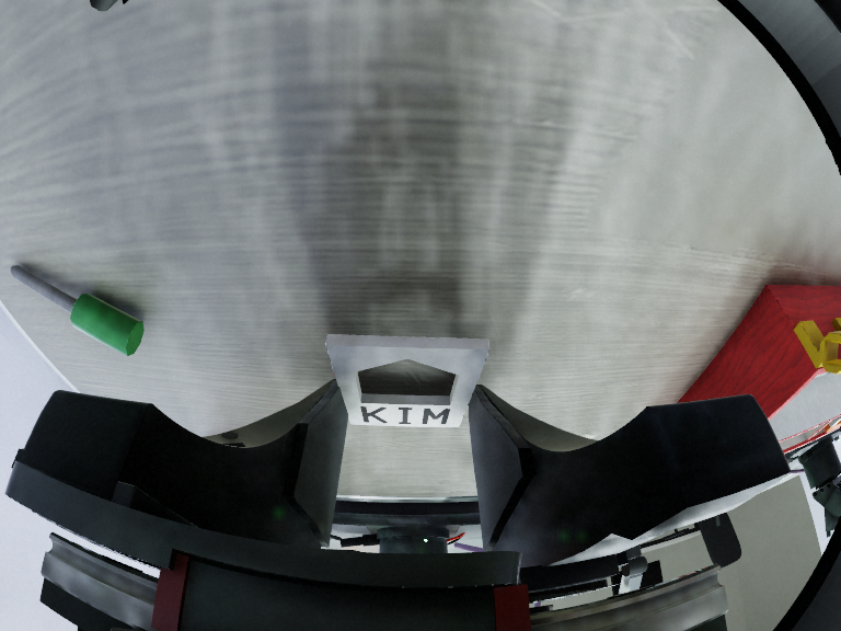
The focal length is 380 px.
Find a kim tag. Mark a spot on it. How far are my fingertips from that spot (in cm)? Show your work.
Where the fingertips would meet: pixel (405, 375), depth ≈ 14.2 cm
Kim tag: pixel (464, 360), depth ≈ 11.3 cm
Forward = object depth - fingertip depth = 11.3 - 14.2 = -2.9 cm
Right of the fingertips ≈ 1.9 cm
Down from the fingertips ≈ -0.9 cm
Distance = √(forward² + right² + down²) = √((-2.9)² + 1.9² + (-0.9)²) = 3.6 cm
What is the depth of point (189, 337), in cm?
13.0
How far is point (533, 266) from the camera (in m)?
0.107
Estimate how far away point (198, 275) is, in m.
0.106
